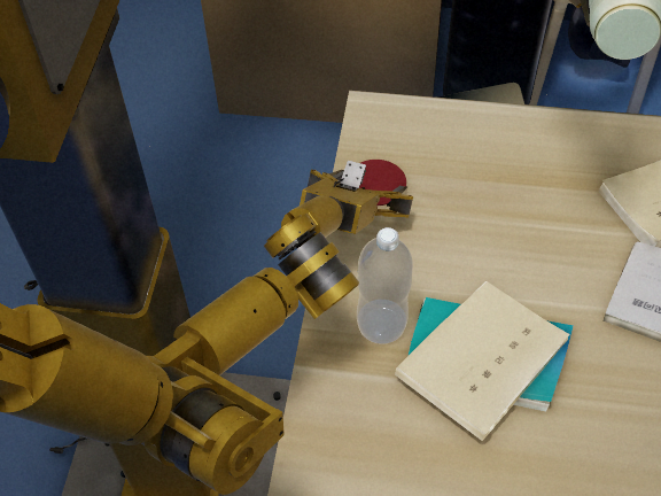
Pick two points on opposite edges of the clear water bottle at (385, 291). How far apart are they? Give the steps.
True size ≈ 6.2 cm
Opposite edges: (359, 289), (408, 293)
Size in the image = √((408 − 359)² + (293 − 289)²) = 49 px
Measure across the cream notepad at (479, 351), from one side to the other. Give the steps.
True size ≈ 13.9 cm
Opposite edges: (443, 321), (524, 390)
Size in the image = √((524 − 443)² + (390 − 321)²) = 106 px
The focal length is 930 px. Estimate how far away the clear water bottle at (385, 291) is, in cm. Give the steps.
Depth = focal length × true size / size in the image = 930 × 6.2 / 49 = 117.7 cm
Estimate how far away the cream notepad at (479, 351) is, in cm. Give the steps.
Depth = focal length × true size / size in the image = 930 × 13.9 / 106 = 122.0 cm
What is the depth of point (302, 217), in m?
1.053
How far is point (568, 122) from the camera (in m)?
1.489
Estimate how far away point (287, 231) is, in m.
1.041
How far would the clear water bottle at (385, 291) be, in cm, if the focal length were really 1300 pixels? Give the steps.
Depth = focal length × true size / size in the image = 1300 × 6.2 / 49 = 164.5 cm
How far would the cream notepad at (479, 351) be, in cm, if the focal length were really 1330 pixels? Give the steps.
Depth = focal length × true size / size in the image = 1330 × 13.9 / 106 = 174.4 cm
